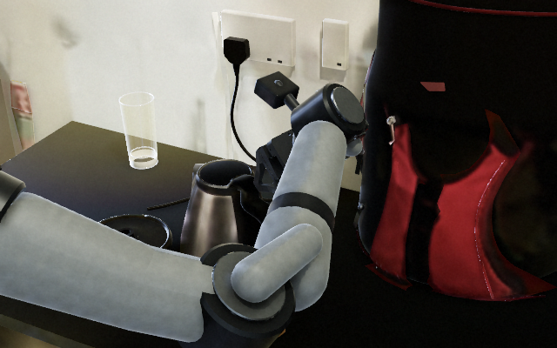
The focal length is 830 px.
The real-world width of the clear drinking glass is close to 0.06 m.
Measured end to end, the clear drinking glass is approximately 0.15 m.
The camera sees the clear drinking glass at a depth of 1.56 m.
